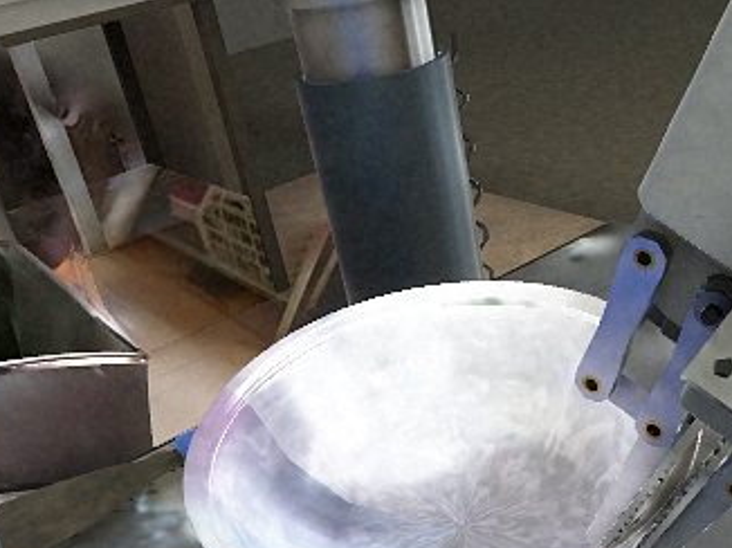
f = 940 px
- farther from lens, the surface at (670,537) or the surface at (380,124): the surface at (380,124)
- 3D distance between the surface at (721,194) and the surface at (380,124): 73.0 centimeters
- the surface at (207,472) depth value: 32.5 centimeters
- the surface at (120,506) depth from viewpoint: 47.4 centimeters
- distance from camera to the surface at (721,194): 18.9 centimeters
- farther target (the surface at (441,526), the surface at (227,531)): the surface at (441,526)
